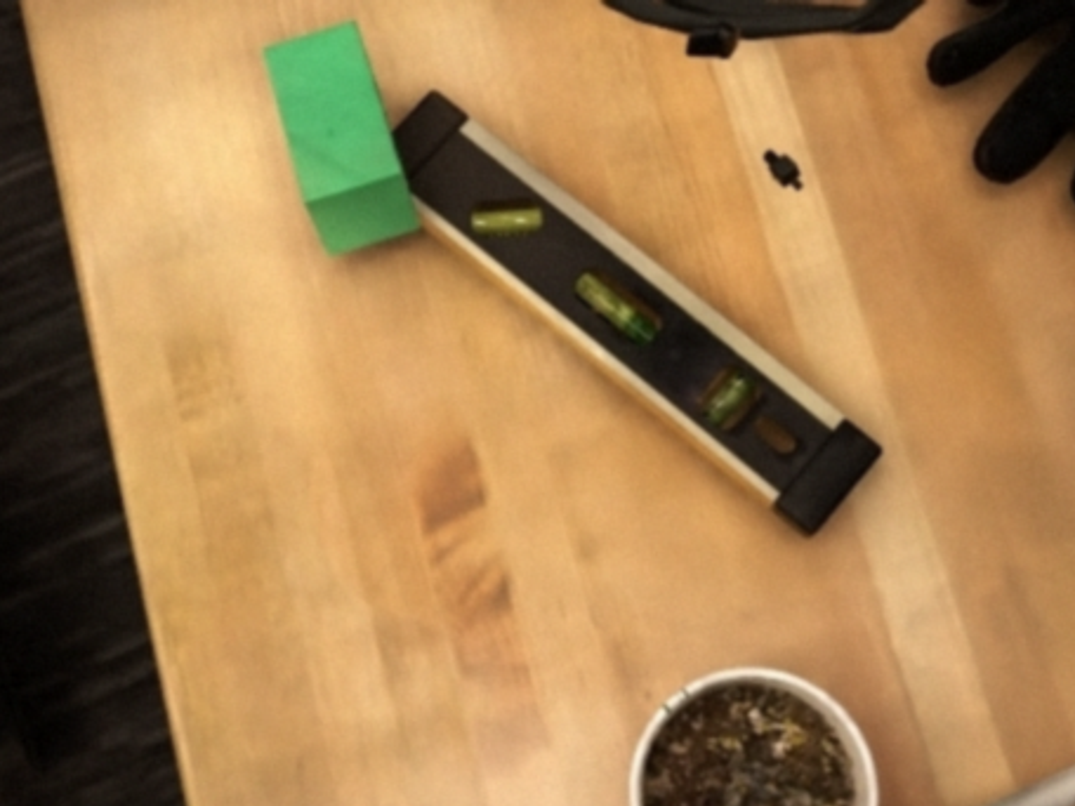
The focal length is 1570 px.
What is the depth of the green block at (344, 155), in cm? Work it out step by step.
Real size ~ 8.2 cm
Endpoints: (307, 35), (371, 242)
Size in pixels = sqrt((371 - 307)**2 + (242 - 35)**2) = 217 px
Depth = focal length * real size / size in pixels = 1570 * 8.2 / 217 = 59.3 cm
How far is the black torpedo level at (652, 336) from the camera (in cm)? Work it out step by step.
Real size ~ 22.1 cm
Endpoints: (396, 127), (846, 494)
Size in pixels = sqrt((846 - 396)**2 + (494 - 127)**2) = 581 px
Depth = focal length * real size / size in pixels = 1570 * 22.1 / 581 = 59.7 cm
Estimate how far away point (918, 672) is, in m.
0.57
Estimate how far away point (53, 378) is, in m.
1.60
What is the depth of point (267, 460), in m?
0.59
